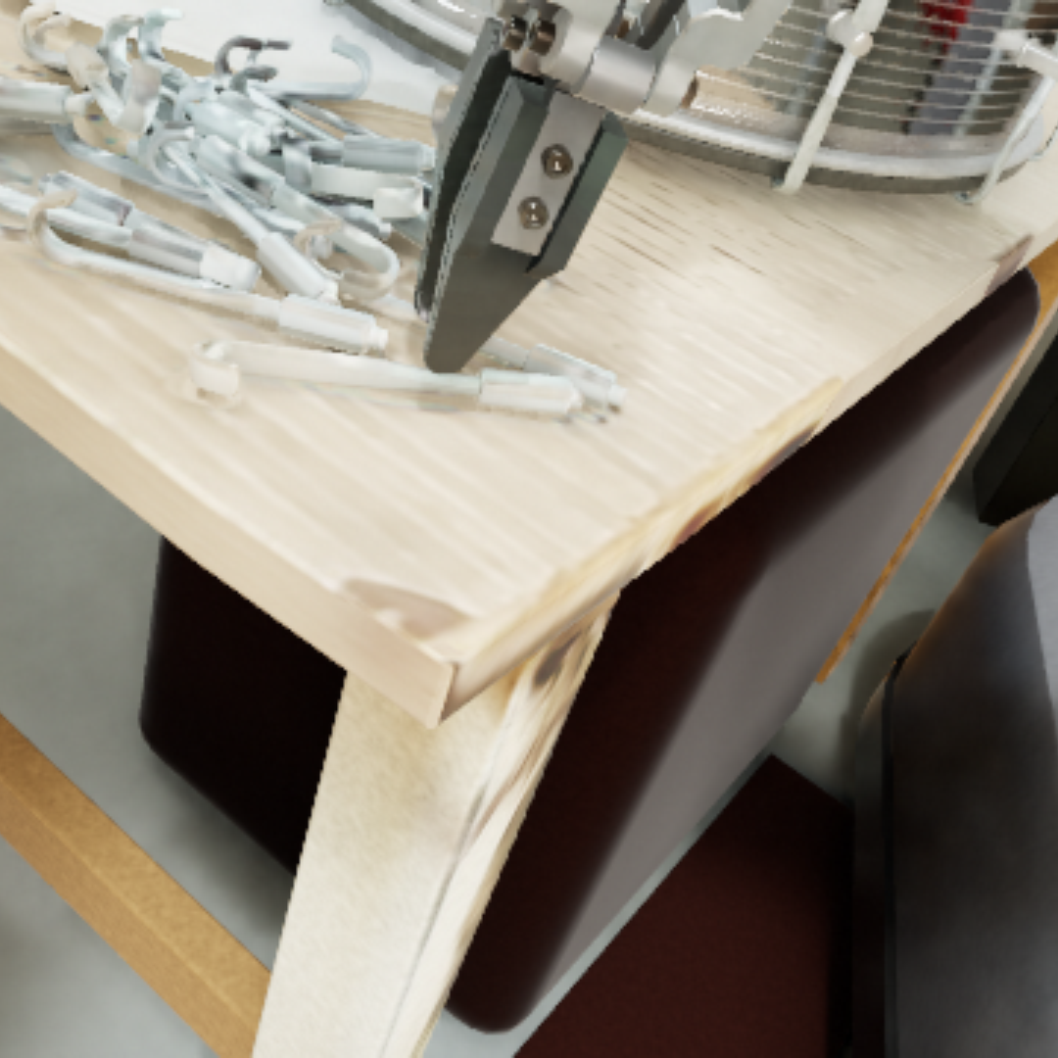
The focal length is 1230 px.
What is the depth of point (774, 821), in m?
0.81
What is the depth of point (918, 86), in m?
0.40
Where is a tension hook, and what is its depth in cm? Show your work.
Position in the image: (506, 389)
Edge pixels: (188, 363), (581, 406)
Size in pixels = √((581 - 188)² + (406 - 363)²) = 395 px
Physical size ≈ 8.3 cm
Depth = focal length × physical size / size in pixels = 1230 × 8.3 / 395 = 25.8 cm
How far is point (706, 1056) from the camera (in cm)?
66.9
